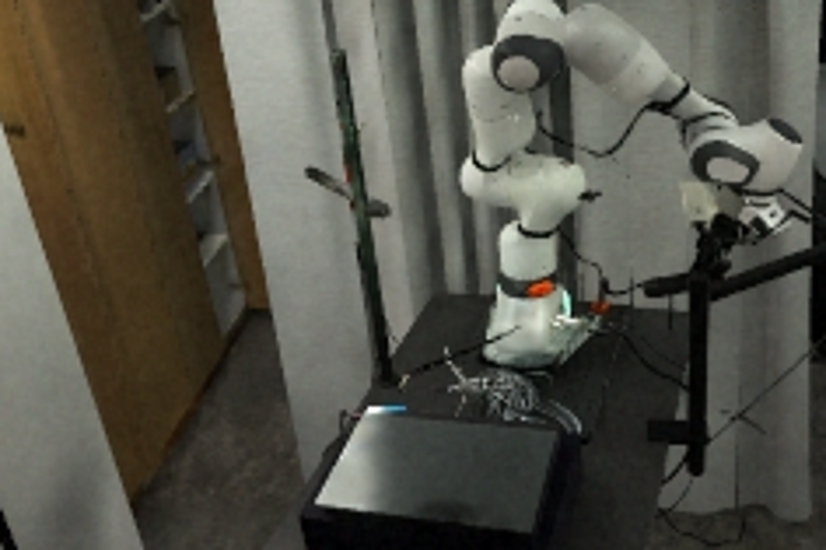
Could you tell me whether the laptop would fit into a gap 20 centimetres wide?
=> no
